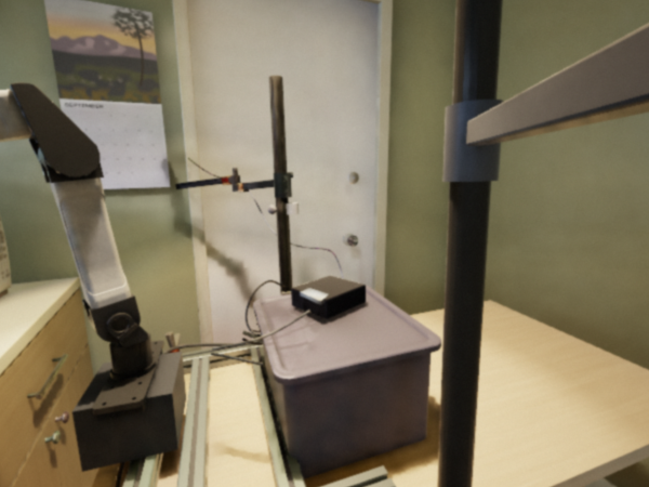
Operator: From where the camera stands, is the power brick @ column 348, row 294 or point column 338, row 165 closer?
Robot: the power brick @ column 348, row 294
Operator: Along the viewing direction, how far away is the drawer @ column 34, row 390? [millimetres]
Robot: approx. 779 millimeters
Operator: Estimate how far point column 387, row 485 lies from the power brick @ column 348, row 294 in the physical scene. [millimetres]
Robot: approx. 331 millimeters
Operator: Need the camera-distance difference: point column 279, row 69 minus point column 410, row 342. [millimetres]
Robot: approx. 763 millimeters
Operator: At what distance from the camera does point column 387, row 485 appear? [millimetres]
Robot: approx. 485 millimeters
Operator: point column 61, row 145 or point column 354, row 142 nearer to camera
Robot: point column 61, row 145
